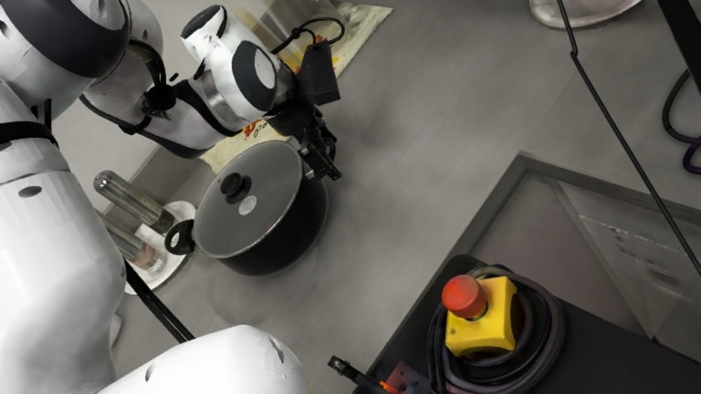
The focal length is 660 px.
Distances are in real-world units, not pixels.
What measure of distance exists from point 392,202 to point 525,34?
1.247ft

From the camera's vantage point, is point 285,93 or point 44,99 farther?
point 285,93

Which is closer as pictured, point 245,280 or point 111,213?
point 245,280

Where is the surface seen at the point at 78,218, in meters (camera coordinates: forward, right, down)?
(0.428, -0.176, 0.014)

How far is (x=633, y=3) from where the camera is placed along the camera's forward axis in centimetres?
102.8

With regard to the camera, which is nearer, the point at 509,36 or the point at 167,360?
the point at 167,360

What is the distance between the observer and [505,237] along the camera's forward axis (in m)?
1.10

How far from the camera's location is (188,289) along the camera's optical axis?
4.285 feet

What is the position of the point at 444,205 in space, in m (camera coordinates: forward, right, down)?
(1.046, 0.148, 0.014)

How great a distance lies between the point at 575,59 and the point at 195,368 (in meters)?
0.55

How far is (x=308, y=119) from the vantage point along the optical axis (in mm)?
1029

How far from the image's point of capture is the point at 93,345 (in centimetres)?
45.7

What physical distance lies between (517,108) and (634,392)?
53.9 cm

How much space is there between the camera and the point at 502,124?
1072mm

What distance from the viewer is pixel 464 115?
1.14 metres

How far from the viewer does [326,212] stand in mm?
1174

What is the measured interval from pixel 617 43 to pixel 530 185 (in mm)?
258
